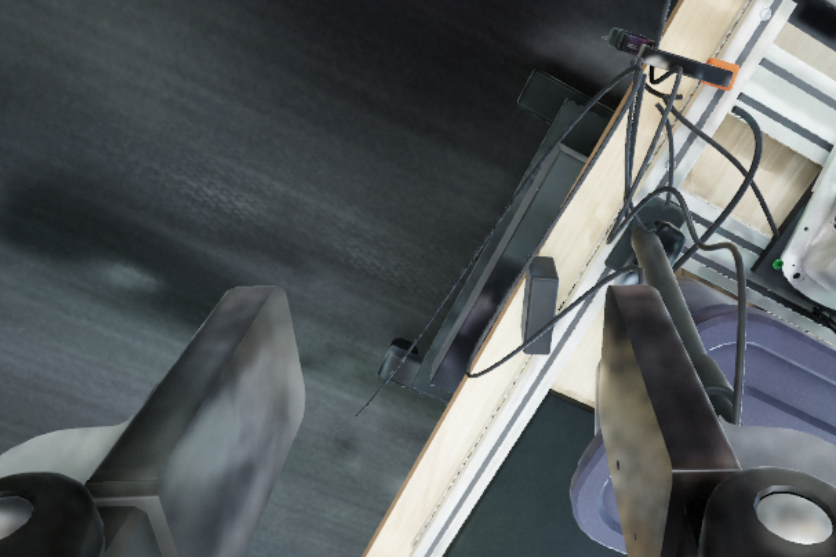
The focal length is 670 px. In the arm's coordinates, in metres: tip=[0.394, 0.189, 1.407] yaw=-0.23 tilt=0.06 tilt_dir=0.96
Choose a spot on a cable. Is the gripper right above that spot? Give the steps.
Cable: at (738, 368)
Where the gripper would land: (483, 11)
Gap right in the picture ≈ 0.157 m
Gap up in the picture ≈ -0.163 m
Picture right, in the arm's axes = (cos(yaw), sin(yaw)) = (cos(-0.23), sin(-0.23)) = (0.974, -0.228)
Picture up, in the arm's axes = (-sin(yaw), cos(yaw)) = (0.228, 0.974)
Move = gap right × picture right + gap up × picture up = 0.157 × (0.974, -0.228) + (-0.163) × (0.228, 0.974) = (0.116, -0.195) m
Target = tip + move = (0.394, 0.189) + (0.116, -0.195) = (0.510, -0.006) m
Length of the move = √(0.116² + (-0.195)²) = 0.227 m
Lined up (within 0.02 m)? 0.227 ≥ 0.02, so no
